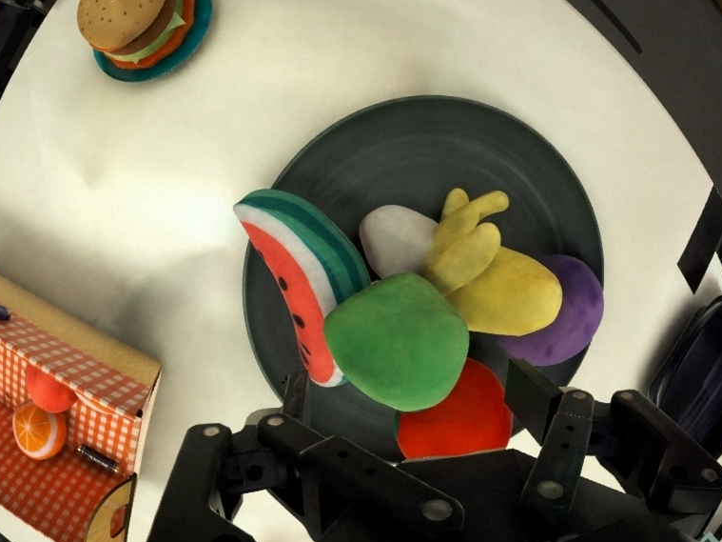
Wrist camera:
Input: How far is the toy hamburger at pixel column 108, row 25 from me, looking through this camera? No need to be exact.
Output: The camera is 0.16 metres from the toy hamburger at pixel column 108, row 25.
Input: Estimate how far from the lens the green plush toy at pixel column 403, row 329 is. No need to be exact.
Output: Its depth is about 0.16 metres.
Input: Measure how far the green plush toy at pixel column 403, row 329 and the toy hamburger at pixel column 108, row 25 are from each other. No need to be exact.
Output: It's about 0.24 metres.
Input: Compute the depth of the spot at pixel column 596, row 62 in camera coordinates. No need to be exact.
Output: Looks like 0.25 metres.
